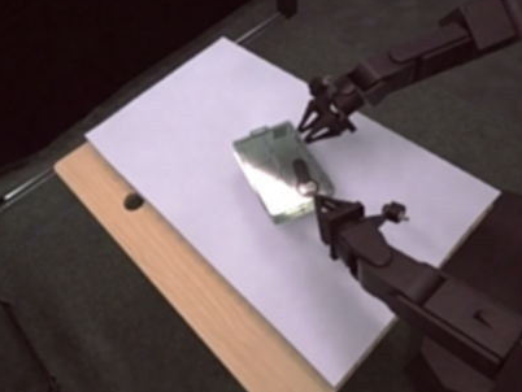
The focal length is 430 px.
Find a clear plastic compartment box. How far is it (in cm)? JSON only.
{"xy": [291, 165], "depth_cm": 82.9}
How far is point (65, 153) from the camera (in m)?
1.92
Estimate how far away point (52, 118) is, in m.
1.82
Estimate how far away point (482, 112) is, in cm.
175.5
